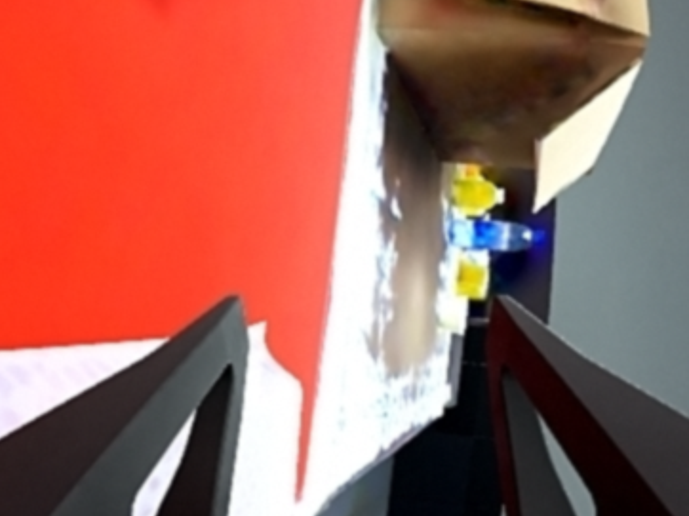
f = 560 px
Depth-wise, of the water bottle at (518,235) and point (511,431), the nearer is point (511,431).
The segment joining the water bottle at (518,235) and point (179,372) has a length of 1.14 m.
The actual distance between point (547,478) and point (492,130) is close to 0.75 m.
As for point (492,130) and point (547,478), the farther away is point (492,130).
